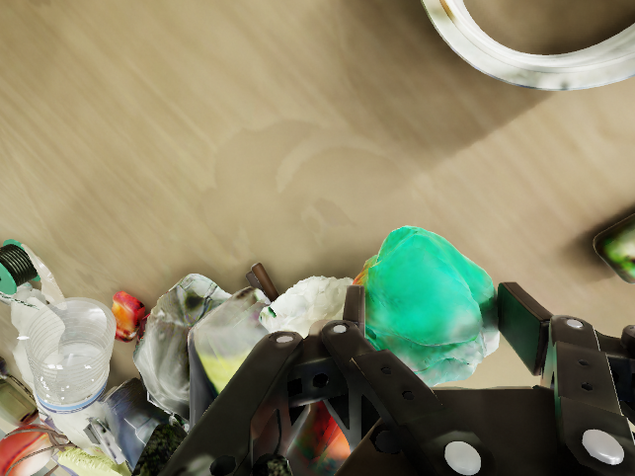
What's the distance from my viewpoint to the plastic water bottle located at <75, 324>? A rough figure will do. Tell me briefly.
=> It's 32 cm away.
How far apart are the surface at <137, 432> and the plastic water bottle located at <75, 324> in real space, point to point? A rough figure will do. Tell me briefly.
=> It comes to 14 cm.
Can you tell me whether the surface at <595, 182> or the surface at <137, 432> is closer to the camera? Tell me briefly.
=> The surface at <595, 182> is closest.
Is the surface at <209, 143> more remote from the camera than the surface at <425, 457>? (yes/no)
=> Yes.
